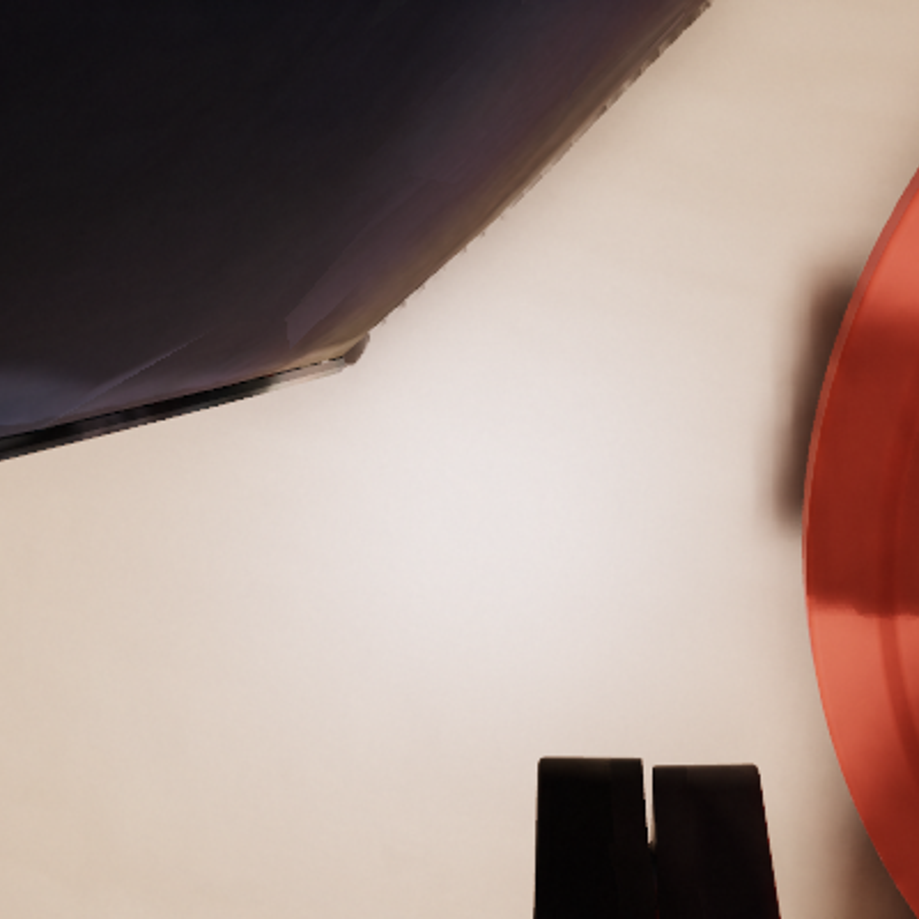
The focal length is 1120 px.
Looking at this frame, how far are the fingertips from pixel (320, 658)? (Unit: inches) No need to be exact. roughly 3 inches
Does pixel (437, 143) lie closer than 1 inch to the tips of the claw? no
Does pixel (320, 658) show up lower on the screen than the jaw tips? no
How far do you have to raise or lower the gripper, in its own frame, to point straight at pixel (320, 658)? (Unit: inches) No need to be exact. 1 inch down
